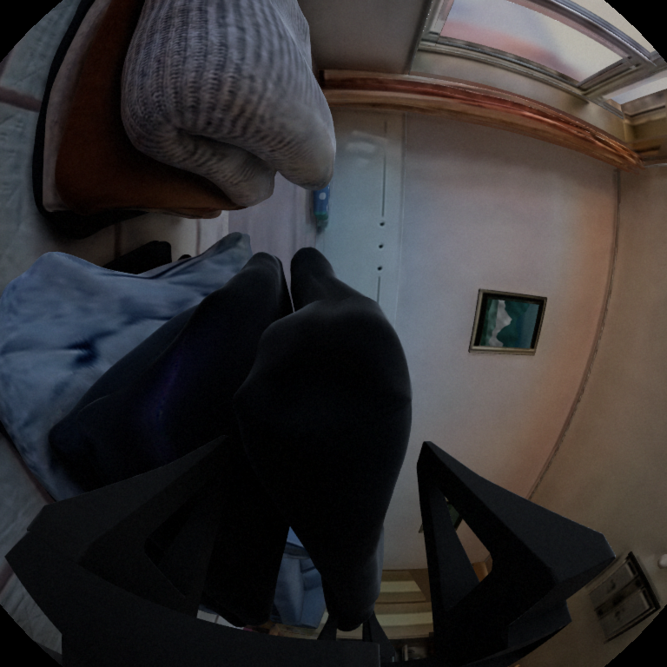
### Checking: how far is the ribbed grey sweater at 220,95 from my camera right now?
0.104 meters.

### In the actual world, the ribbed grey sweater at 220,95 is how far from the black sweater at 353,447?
0.159 meters.

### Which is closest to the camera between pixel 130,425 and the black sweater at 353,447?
The black sweater at 353,447.

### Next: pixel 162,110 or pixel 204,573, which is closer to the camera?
Pixel 204,573.

